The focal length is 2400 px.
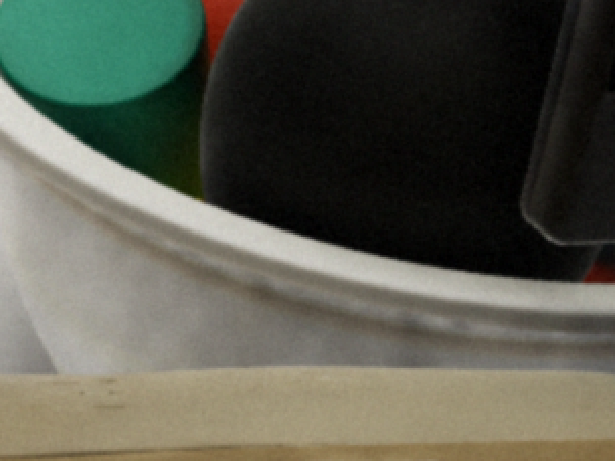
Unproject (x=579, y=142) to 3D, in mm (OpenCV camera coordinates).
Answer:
(30, -10, 270)

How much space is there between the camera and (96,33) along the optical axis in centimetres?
32.8

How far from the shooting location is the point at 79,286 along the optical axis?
0.327m

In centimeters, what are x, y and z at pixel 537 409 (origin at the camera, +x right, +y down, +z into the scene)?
(2.4, 1.8, 24.7)

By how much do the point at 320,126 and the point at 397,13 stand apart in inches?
0.66

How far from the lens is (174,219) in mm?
293

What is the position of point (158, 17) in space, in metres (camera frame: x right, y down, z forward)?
(-0.020, -0.029, 0.329)

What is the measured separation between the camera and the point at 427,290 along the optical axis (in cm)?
28.8

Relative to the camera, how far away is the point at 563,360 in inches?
12.18

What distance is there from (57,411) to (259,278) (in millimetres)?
55

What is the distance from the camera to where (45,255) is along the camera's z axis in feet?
1.092

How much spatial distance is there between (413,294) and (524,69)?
0.101ft

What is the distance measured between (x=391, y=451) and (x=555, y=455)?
0.051ft

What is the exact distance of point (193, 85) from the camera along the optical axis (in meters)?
0.328

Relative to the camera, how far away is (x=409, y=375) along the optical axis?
0.875ft

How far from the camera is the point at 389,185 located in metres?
0.292
